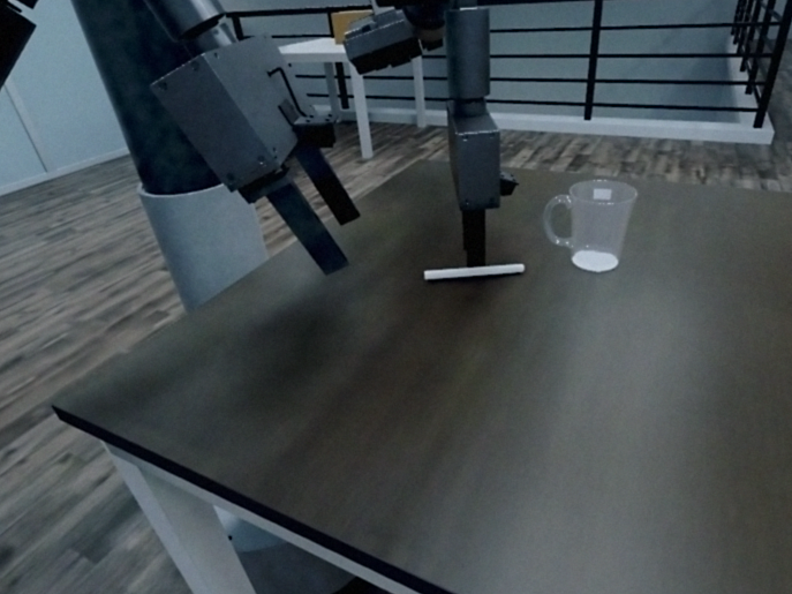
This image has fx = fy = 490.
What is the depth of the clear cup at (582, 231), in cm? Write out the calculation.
True span: about 11.8 cm
Edge pixels: (574, 263), (597, 179)
Span in the image = sqrt((597 - 574)^2 + (263 - 179)^2) = 87 px
Depth = focal length * true span / span in the image = 490 * 11.8 / 87 = 66.5 cm
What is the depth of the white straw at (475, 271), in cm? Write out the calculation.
True span: about 13.5 cm
Edge pixels: (424, 275), (524, 268)
Span in the image = sqrt((524 - 424)^2 + (275 - 268)^2) = 100 px
Depth = focal length * true span / span in the image = 490 * 13.5 / 100 = 66.2 cm
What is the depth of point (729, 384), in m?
0.47
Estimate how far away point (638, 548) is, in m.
0.34
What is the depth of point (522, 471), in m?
0.40
